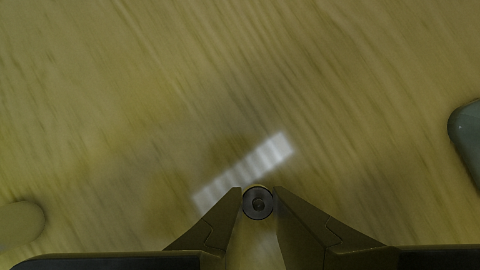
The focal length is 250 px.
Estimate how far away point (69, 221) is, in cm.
13.6
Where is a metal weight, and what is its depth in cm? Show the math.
Pixel: (257, 197)
Endpoints: (257, 183), (257, 220)
Apparent span = 220 - 183 = 37 px
Real span ≈ 1.5 cm
Depth = focal length · real span / apparent span = 250 · 1.5 / 37 = 10.1 cm
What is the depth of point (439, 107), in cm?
14.5
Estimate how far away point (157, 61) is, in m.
0.14
